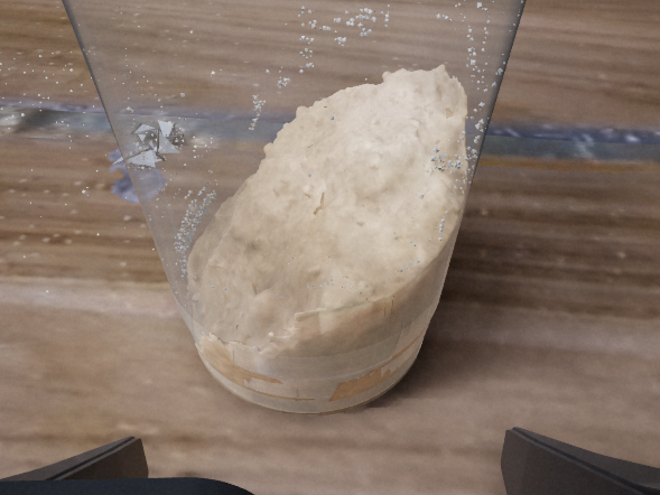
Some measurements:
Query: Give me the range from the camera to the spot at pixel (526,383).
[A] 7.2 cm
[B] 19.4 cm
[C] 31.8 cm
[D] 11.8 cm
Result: B
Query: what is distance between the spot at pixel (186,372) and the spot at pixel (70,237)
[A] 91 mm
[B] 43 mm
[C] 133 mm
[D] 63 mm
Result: D
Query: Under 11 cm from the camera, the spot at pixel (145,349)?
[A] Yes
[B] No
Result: B
